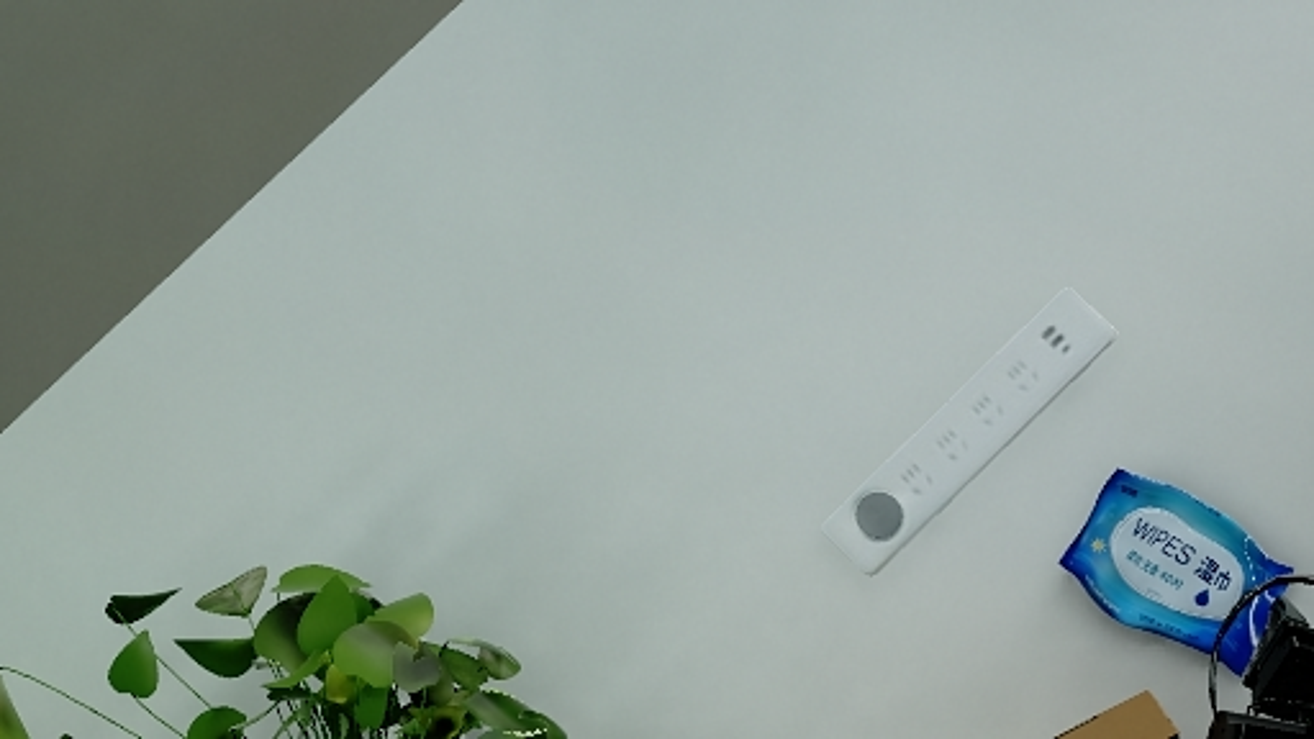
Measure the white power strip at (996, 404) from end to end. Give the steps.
Physical span ≈ 29.5 cm
Endpoints: (844, 554), (1093, 310)
Apparent span = √((1093 − 844)² + (554 − 310)²) = 349 px
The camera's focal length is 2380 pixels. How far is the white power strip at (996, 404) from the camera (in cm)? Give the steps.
Depth = focal length × physical span / apparent span = 2380 × 29.5 / 349 = 201.2 cm
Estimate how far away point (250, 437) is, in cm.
207.4
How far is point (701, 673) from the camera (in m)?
1.988
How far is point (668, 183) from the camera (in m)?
2.080
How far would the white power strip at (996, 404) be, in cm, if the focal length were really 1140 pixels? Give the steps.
Depth = focal length × physical span / apparent span = 1140 × 29.5 / 349 = 96.4 cm
